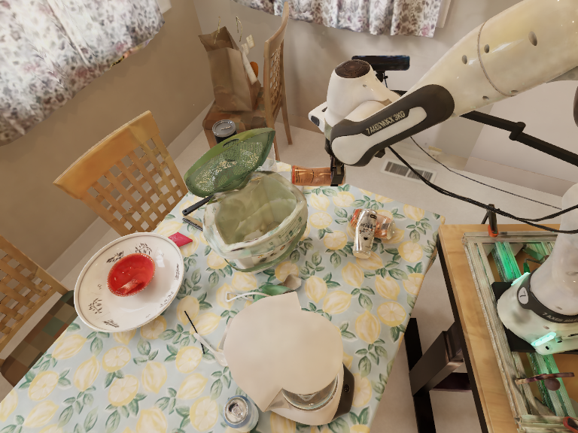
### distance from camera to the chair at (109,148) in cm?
127.6 centimetres from the camera.

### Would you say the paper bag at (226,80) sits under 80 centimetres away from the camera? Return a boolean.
False

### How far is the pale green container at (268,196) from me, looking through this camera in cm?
About 109.7 centimetres from the camera.

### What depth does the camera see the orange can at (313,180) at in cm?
Estimated at 95.6 centimetres.

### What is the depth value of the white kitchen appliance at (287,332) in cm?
Close to 67.0 centimetres.

